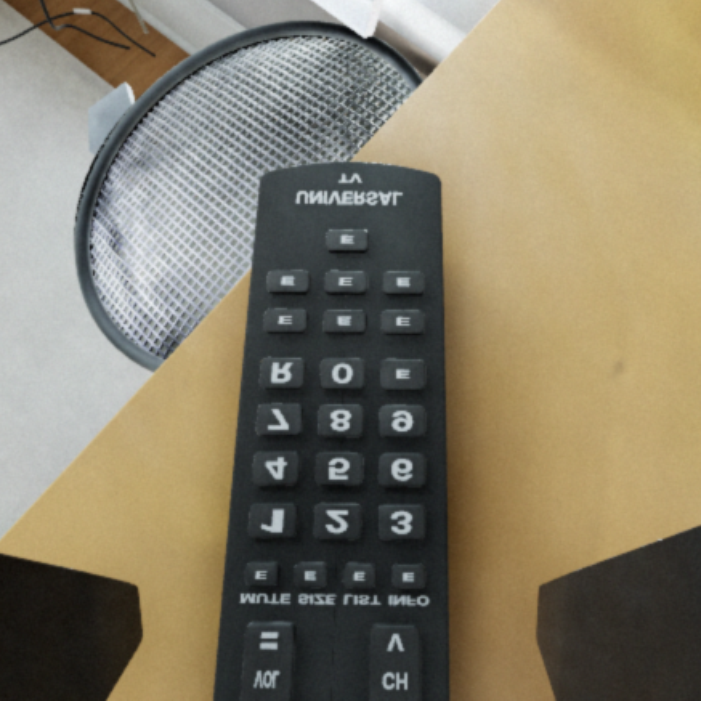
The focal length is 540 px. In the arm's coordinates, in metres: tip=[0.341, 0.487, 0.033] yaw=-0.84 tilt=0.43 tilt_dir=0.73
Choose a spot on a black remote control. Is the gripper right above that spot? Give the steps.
Black remote control: at (371, 385)
Where the gripper would land: (346, 589)
Error right in the image: about 0.005 m
Error up in the image: about 0.043 m
Image right, in the arm's axes = (cos(yaw), sin(yaw)) = (cos(-0.84), sin(-0.84)) = (0.667, -0.745)
Image up, in the arm's axes = (-sin(yaw), cos(yaw)) = (0.745, 0.667)
Move = error right * image right + error up * image up = 0.005 * (0.667, -0.745) + 0.043 * (0.745, 0.667) = (0.035, 0.025) m
Target = tip + move = (0.341, 0.487) + (0.035, 0.025) = (0.376, 0.512) m
Length of the move = sqrt(0.035^2 + 0.025^2) = 0.043 m
Lined up (within 0.02 m)? 0.043 >= 0.02, so no
